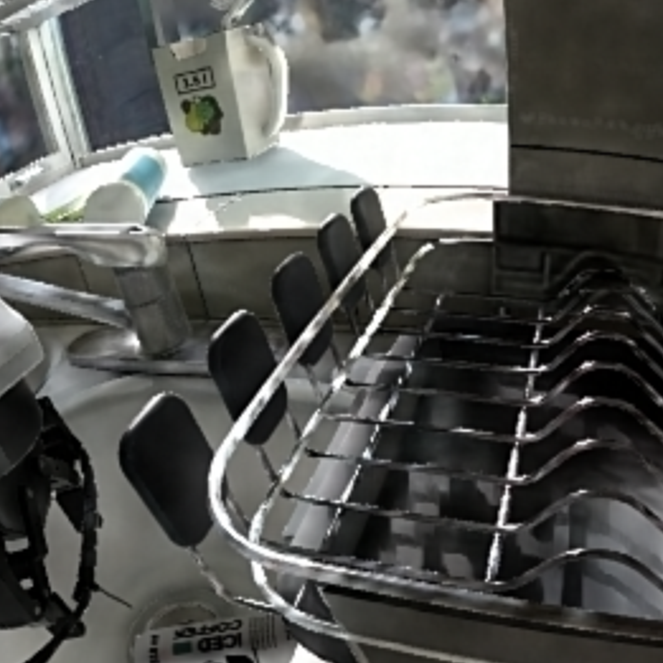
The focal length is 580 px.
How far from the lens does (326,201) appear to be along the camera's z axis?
1.726 ft

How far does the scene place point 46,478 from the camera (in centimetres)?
32.1

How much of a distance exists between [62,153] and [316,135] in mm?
553

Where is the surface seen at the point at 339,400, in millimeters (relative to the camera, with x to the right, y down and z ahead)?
(5, 49, 413)

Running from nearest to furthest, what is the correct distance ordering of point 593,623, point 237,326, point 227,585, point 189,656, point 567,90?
point 593,623 → point 237,326 → point 567,90 → point 189,656 → point 227,585

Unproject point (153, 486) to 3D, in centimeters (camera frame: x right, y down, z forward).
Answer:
(-6.3, 5.1, 18.9)

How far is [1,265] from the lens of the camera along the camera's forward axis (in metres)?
0.64

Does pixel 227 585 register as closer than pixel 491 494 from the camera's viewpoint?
No

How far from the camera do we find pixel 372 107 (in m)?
0.82

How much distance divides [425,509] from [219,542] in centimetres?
31.7

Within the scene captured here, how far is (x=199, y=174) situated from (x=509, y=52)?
482 millimetres

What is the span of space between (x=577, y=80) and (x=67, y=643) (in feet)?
2.09

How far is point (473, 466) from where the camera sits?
0.31m

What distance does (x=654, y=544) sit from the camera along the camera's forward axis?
0.24m

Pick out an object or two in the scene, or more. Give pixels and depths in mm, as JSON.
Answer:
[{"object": "white container", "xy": [219, 92], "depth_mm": 691}]

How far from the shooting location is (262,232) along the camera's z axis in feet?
1.60

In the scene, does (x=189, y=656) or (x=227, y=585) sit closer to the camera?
(x=189, y=656)

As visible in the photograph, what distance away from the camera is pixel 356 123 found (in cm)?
83.9
